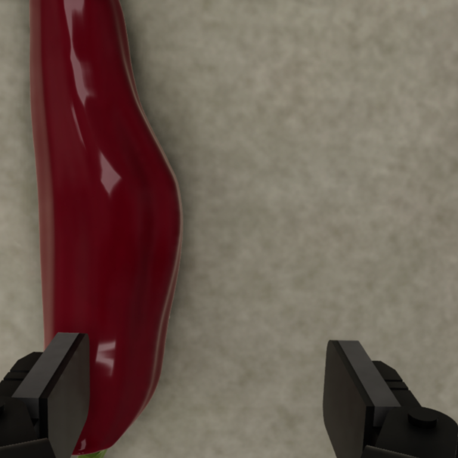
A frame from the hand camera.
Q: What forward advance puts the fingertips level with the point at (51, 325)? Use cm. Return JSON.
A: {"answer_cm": 3.0}
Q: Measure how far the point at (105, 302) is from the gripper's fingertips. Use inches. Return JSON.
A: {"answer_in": 1.5}
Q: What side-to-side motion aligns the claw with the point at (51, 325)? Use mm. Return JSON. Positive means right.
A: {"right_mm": -45}
